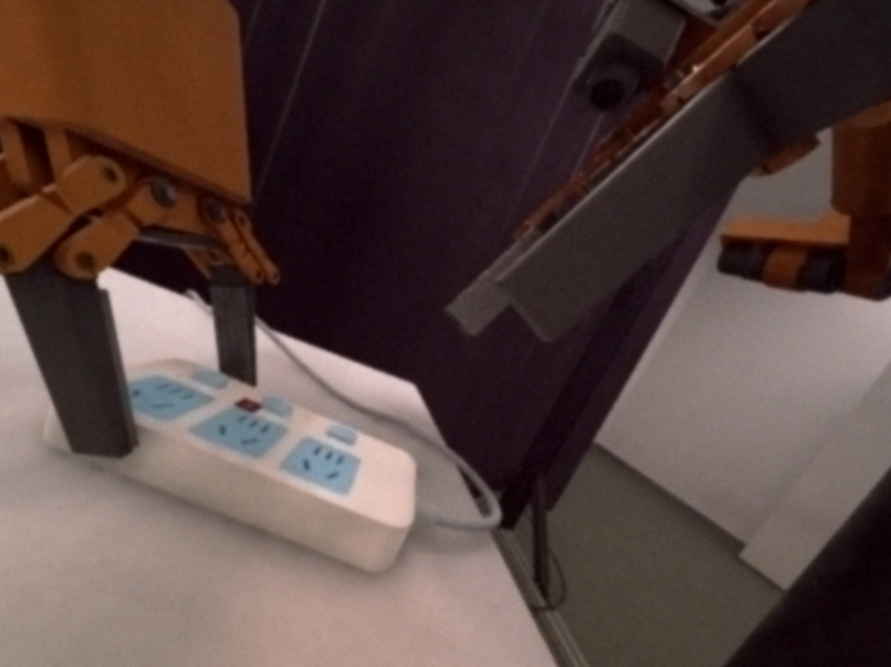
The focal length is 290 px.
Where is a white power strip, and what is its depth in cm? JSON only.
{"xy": [332, 508], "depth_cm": 12.4}
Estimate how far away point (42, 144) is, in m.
0.093
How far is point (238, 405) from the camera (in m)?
0.159
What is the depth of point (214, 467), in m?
0.121
